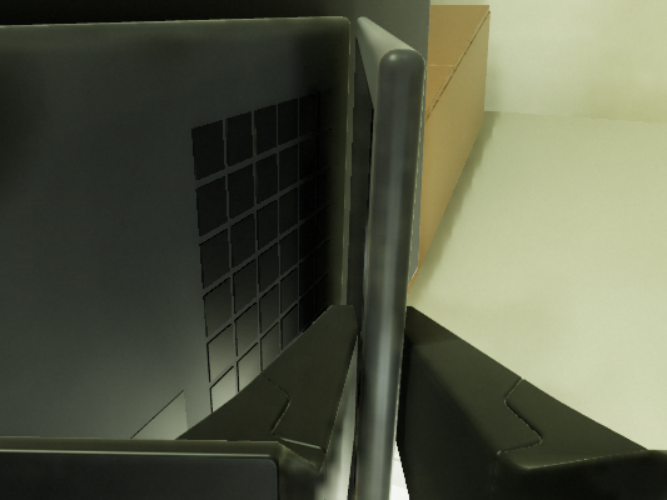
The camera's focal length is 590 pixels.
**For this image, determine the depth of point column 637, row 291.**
About 158.1 cm

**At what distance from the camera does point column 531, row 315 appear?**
About 155.0 cm

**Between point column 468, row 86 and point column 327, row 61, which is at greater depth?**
Point column 468, row 86

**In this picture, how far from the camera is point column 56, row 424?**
About 14.4 cm

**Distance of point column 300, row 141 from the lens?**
About 24.8 cm

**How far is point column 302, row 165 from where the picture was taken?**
About 25.2 cm

